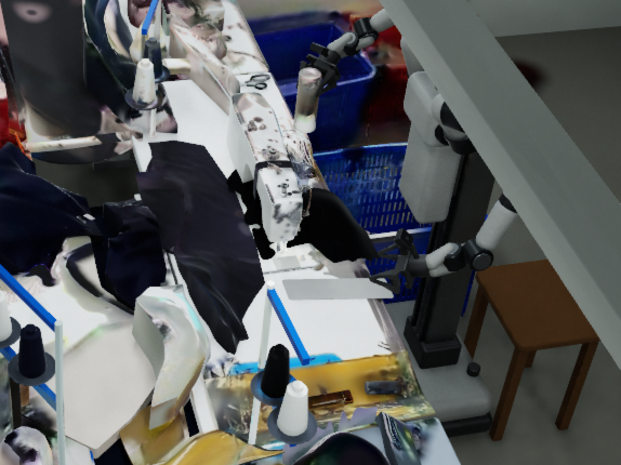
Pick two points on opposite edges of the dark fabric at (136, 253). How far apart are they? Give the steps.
True span ≈ 15.5 cm
Edges: (107, 256), (162, 251)
Span in the image = √((162 − 107)² + (256 − 251)²) = 55 px
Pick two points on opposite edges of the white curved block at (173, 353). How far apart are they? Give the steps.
True span ≈ 15.7 cm
Edges: (148, 358), (210, 346)
Span in the image = √((210 − 148)² + (358 − 346)²) = 63 px
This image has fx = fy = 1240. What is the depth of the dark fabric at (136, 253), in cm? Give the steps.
Depth = focal length × true span ÷ span in the image = 1240 × 15.5 ÷ 55 = 349.5 cm
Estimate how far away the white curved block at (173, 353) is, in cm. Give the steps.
Depth = focal length × true span ÷ span in the image = 1240 × 15.7 ÷ 63 = 309.0 cm
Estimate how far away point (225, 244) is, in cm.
341.7
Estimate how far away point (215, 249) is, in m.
3.394
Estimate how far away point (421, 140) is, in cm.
335.9
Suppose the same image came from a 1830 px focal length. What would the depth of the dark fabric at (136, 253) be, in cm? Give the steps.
Depth = focal length × true span ÷ span in the image = 1830 × 15.5 ÷ 55 = 515.7 cm
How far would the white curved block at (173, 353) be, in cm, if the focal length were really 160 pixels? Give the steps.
Depth = focal length × true span ÷ span in the image = 160 × 15.7 ÷ 63 = 39.9 cm
